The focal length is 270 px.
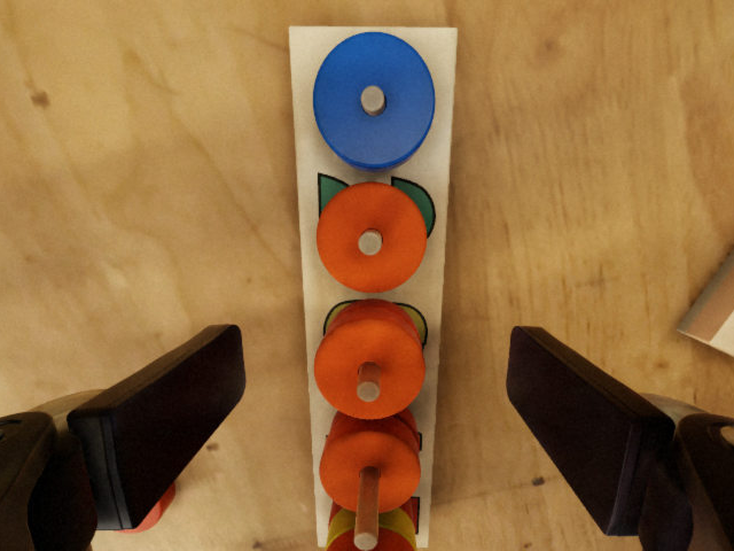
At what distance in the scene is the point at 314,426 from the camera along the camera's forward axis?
0.388ft

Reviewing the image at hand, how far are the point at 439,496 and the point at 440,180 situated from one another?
15.3 centimetres

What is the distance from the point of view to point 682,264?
105 mm

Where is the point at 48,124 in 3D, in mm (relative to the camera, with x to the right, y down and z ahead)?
(-118, -57, 112)

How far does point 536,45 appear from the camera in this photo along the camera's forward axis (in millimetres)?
93

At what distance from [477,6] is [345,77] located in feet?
0.19

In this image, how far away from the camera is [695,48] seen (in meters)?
0.09

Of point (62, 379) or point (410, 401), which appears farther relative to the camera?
point (62, 379)

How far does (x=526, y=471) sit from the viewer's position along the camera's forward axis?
13.2 cm

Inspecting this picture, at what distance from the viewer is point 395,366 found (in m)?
0.09

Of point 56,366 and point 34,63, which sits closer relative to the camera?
point 34,63

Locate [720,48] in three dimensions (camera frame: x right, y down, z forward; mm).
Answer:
(127, -80, 89)

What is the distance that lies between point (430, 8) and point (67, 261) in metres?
0.17

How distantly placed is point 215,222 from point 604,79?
0.16 m

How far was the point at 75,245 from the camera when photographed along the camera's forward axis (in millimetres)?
121

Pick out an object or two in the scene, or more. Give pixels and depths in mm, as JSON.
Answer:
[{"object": "blue ring", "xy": [367, 55], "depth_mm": 78}, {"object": "orange ring", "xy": [403, 382], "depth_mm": 89}]

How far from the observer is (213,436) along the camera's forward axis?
0.14 metres
